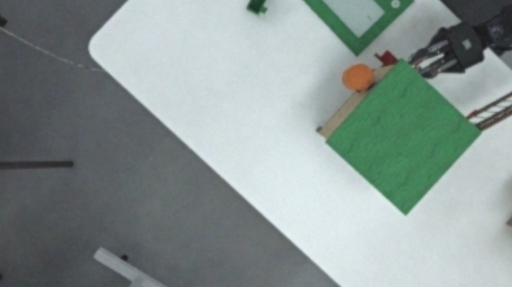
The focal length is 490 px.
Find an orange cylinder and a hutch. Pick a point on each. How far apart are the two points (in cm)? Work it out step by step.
Orange cylinder: at (356, 77), depth ≈ 86.6 cm
Hutch: at (399, 113), depth ≈ 83.6 cm
Gap in the image plane ≈ 9.3 cm
Depth gap = 86.6 − 83.6 = 3.0 cm
Distance = √(gap in the image plane² + depth gap²) = √(9.3² + 3.0²) = 9.8 cm
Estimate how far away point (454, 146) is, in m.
0.841
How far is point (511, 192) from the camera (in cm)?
107.2
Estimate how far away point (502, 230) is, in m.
1.071
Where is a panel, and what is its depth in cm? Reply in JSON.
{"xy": [352, 12], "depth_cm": 104.4}
